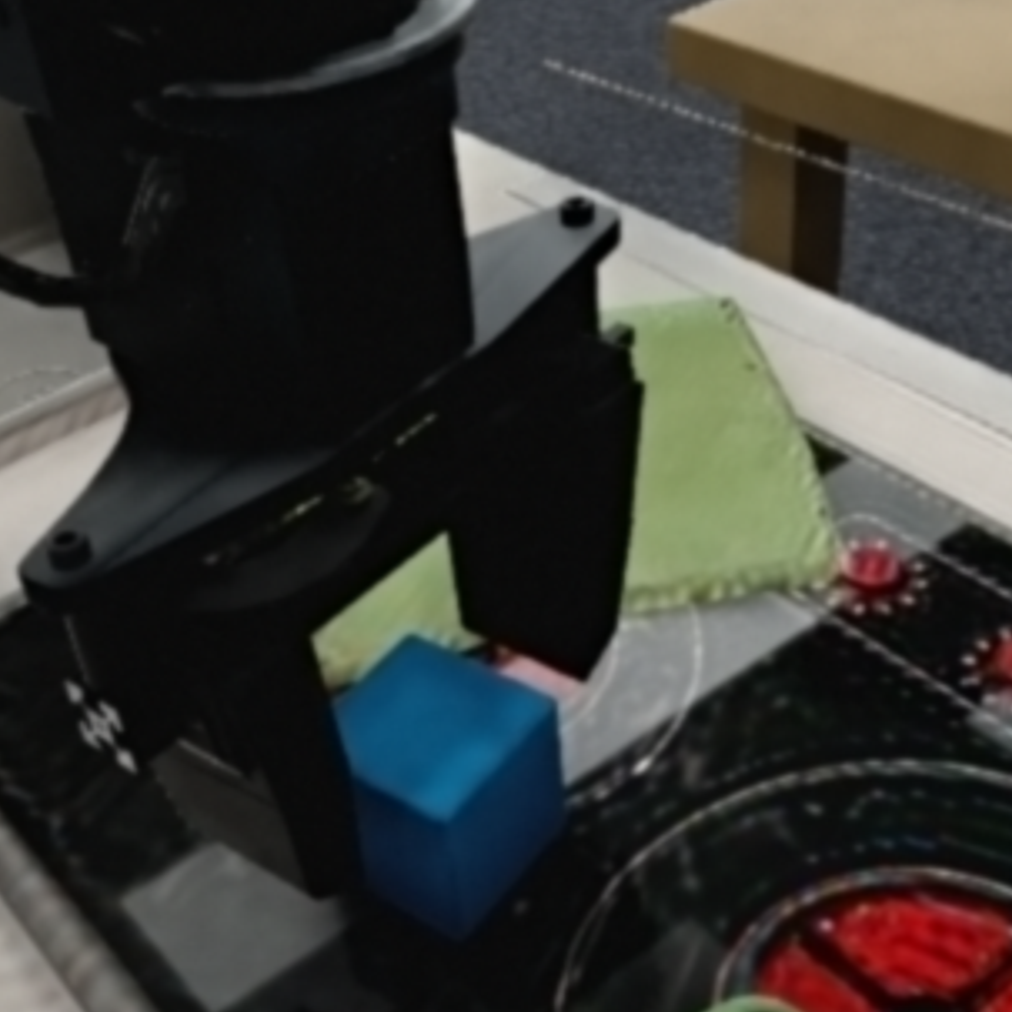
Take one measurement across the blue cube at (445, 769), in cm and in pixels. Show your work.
Actual span: about 4.1 cm
Opposite edges: (374, 893), (501, 675)
Apparent span = sqrt((501 - 374)^2 + (893 - 675)^2) = 252 px
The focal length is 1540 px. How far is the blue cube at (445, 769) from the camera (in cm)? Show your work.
Depth = focal length * actual span / apparent span = 1540 * 4.1 / 252 = 25.1 cm
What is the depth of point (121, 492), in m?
0.179
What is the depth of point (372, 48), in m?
0.154
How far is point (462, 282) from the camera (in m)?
0.186
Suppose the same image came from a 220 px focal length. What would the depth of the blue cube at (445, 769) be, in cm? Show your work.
Depth = focal length * actual span / apparent span = 220 * 4.1 / 252 = 3.6 cm
